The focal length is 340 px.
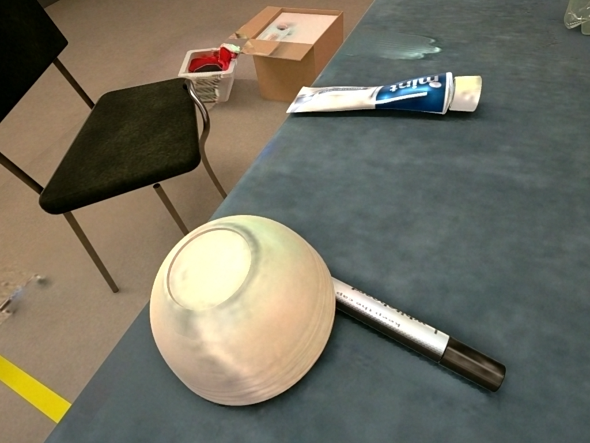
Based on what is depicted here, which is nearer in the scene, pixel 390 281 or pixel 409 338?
pixel 409 338

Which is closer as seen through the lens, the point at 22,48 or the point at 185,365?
the point at 185,365

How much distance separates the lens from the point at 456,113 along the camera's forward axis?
1.056 ft

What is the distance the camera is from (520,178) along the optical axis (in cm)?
26.5

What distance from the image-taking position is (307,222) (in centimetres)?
26.2

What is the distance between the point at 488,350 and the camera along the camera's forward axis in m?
0.191

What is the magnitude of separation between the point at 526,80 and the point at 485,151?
0.123m

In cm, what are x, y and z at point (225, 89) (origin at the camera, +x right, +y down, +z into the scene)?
(-37.0, -70.5, 179.3)

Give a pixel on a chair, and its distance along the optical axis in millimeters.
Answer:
[124,160], 981 millimeters

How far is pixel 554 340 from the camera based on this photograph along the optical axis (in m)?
0.190

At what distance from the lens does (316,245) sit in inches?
9.78

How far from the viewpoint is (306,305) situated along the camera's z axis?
17.3 cm

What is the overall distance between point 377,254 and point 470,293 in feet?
0.205

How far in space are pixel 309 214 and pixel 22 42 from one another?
3.759ft

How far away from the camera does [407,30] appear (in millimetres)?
436

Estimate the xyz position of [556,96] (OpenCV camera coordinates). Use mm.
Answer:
(250, -119, 320)

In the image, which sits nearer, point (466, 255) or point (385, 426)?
point (385, 426)

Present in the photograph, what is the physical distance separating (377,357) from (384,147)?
7.30 inches
